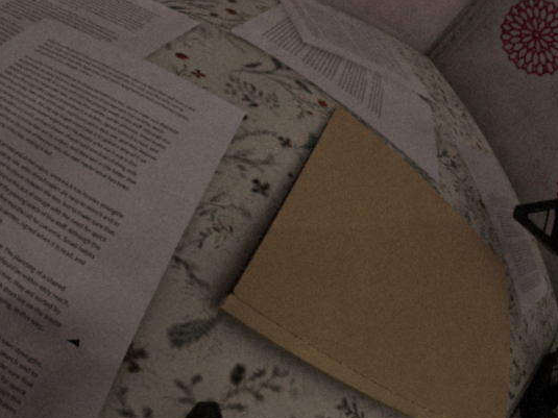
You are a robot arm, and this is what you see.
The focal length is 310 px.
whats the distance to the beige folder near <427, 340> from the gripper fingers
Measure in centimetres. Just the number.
18.0
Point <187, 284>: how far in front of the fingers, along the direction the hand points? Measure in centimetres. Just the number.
8.1
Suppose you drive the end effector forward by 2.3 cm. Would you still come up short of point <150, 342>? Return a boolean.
True
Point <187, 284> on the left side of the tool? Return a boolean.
True
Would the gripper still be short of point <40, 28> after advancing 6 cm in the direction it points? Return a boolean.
True
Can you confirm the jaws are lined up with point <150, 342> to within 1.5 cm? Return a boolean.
False
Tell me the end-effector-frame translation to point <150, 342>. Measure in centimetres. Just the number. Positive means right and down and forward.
[-3.4, 1.3, 5.5]
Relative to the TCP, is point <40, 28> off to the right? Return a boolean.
False
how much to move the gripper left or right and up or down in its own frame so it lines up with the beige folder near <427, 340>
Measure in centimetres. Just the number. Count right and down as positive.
[14.2, 5.2]
